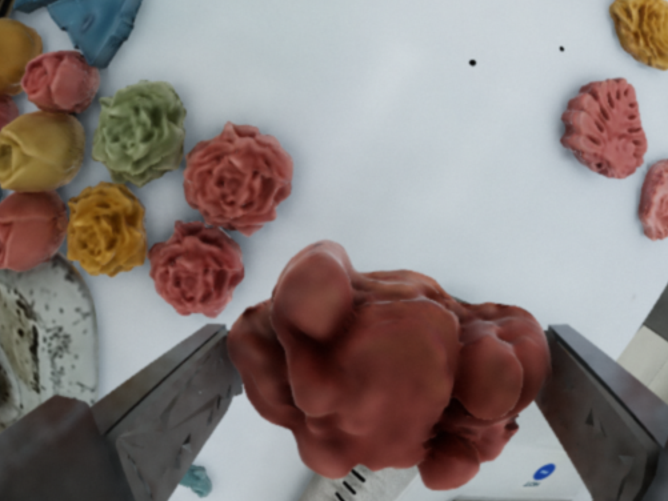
Operator: what is distance of pixel x=495, y=112 to the camera
[millimeters] Number only.
Robot: 164
Operator: I want to know how far pixel x=466, y=243 is from the camera. [millimeters] Number only.
Robot: 185
Operator: distance from camera to the orange peony at x=644, y=12? [millimeters] Number only.
Robot: 126
